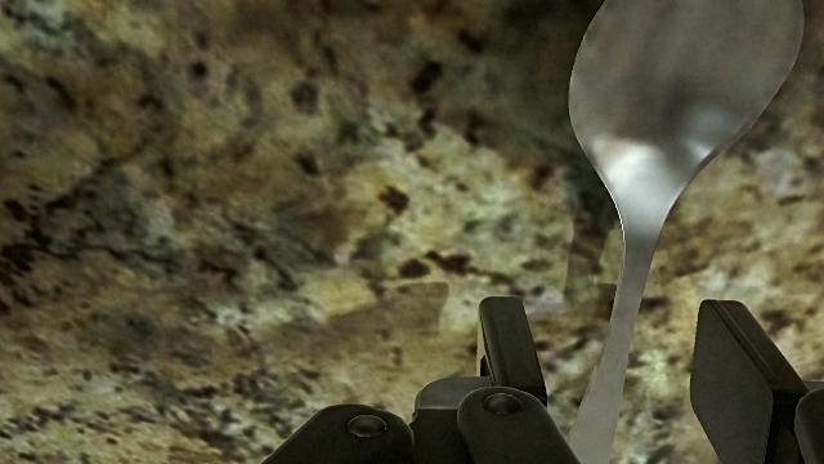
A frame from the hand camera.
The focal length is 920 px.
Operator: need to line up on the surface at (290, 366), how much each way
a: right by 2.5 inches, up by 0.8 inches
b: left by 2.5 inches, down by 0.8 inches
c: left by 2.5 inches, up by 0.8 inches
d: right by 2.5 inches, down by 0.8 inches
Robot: b
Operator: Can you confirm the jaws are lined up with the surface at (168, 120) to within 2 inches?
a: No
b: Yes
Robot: a
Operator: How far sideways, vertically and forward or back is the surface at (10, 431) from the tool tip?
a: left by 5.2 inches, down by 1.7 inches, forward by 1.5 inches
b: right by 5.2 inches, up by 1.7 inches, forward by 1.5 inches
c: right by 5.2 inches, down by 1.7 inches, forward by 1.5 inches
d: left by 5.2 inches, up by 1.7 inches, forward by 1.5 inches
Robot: a
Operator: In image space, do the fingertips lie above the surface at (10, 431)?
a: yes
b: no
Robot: a
